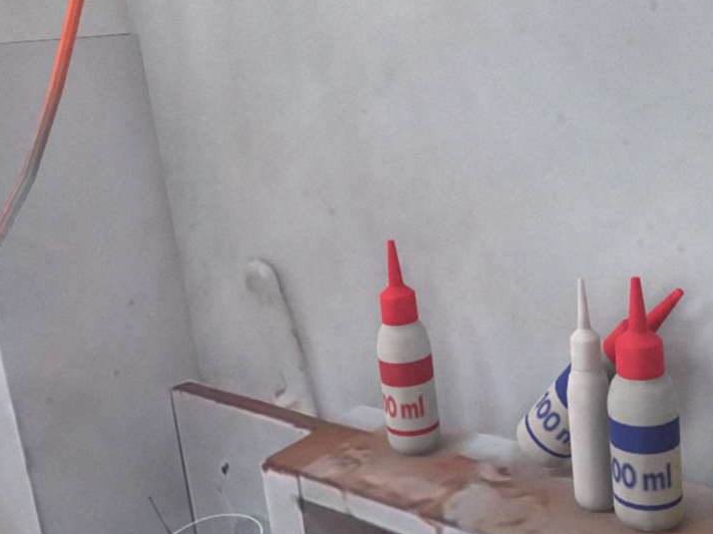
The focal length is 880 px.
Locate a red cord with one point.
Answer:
(18, 190)

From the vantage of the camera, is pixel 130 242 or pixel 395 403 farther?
pixel 130 242

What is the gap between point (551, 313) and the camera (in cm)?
57.4

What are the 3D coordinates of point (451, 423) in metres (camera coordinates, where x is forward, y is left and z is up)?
(0.658, -0.071, -0.117)

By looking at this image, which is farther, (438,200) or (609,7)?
(438,200)

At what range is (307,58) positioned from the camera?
66.0cm

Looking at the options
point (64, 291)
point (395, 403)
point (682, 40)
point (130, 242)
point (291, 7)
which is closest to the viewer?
point (682, 40)

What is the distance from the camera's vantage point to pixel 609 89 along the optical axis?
50.8cm

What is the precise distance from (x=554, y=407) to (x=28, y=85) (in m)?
0.487

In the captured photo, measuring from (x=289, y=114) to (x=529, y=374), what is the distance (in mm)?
273

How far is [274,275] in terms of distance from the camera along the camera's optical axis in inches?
29.60

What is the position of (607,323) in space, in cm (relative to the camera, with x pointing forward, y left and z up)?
(54.8, -15.6, -3.5)

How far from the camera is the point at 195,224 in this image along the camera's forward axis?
80.9 centimetres

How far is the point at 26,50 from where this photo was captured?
712 mm

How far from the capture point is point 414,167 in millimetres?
619

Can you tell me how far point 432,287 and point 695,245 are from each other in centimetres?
19.6

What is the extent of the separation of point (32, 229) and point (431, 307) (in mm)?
338

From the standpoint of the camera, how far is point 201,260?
0.818 m
